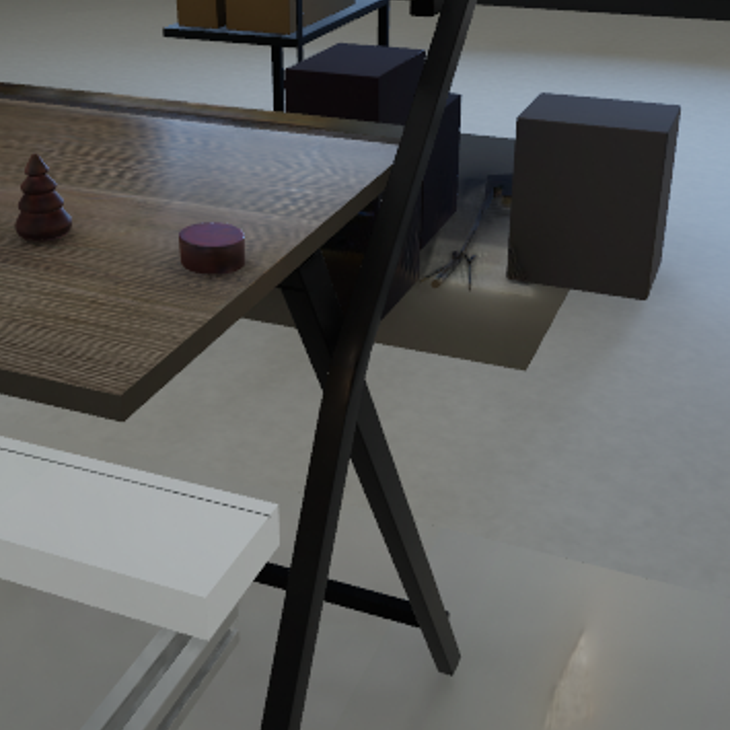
I'm checking: the dark red ridged cone at x=31, y=225 further than 1000 mm from the camera? (yes/no)
Answer: no
I'm checking: the purple red short cylinder at x=212, y=253 further than 1000 mm from the camera? (yes/no)
Answer: no
I'm checking: the spot at x=397, y=554 further than 1300 mm from the camera? (yes/no)
Answer: no
I'm checking: the spot at x=210, y=3 further than 6000 mm from the camera? (yes/no)
Answer: no
I'm checking: the spot at x=118, y=702 further than 800 mm from the camera? (yes/no)
Answer: no
I'm checking: the spot at x=21, y=175 further than 550 mm from the camera? (yes/no)
Answer: yes
